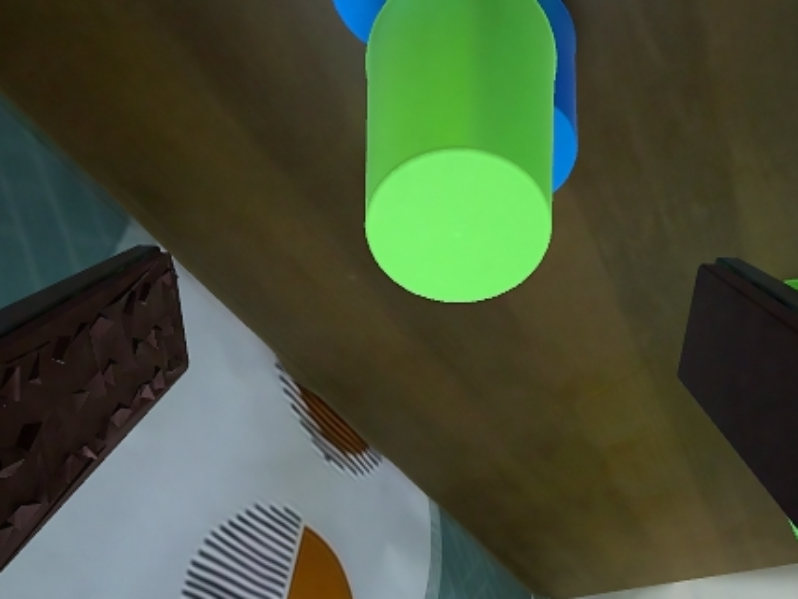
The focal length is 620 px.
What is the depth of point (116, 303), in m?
0.078
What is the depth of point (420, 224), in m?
0.139
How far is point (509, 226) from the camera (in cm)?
13.9
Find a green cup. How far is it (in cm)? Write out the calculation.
Location: (476, 241)
Edge pixels: (367, 151), (553, 151)
Size in pixels = 553 - 367 = 186 px
Actual size: about 4.4 cm
Distance from the camera = focal length * actual size / size in pixels = 620 * 4.4 / 186 = 14.7 cm
